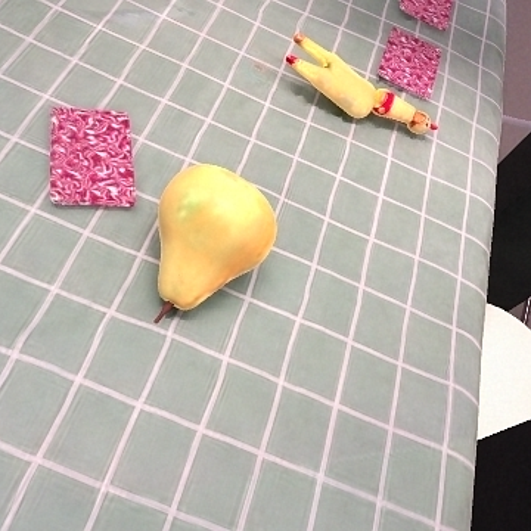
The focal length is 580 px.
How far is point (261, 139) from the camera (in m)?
0.47
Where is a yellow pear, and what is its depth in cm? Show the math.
Position in the image: (210, 201)
Opposite edges: (160, 242), (271, 246)
Span in the image = sqrt((271 - 160)**2 + (246 - 242)**2) = 111 px
Real span ~ 6.8 cm
Distance = focal length * real span / span in the image = 580 * 6.8 / 111 = 35.5 cm
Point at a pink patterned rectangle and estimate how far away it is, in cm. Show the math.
Position in the image: (400, 59)
Opposite edges: (385, 51), (436, 74)
Span in the image = sqrt((436 - 385)**2 + (74 - 51)**2) = 56 px
Real span ~ 5.6 cm
Distance = focal length * real span / span in the image = 580 * 5.6 / 56 = 58.0 cm
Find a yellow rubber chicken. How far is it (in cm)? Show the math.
Position in the image: (369, 99)
Opposite edges: (346, 111), (366, 81)
Span in the image = sqrt((366 - 346)**2 + (111 - 81)**2) = 36 px
Real span ~ 3.1 cm
Distance = focal length * real span / span in the image = 580 * 3.1 / 36 = 49.9 cm
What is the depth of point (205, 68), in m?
0.50
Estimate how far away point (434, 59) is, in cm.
58.7
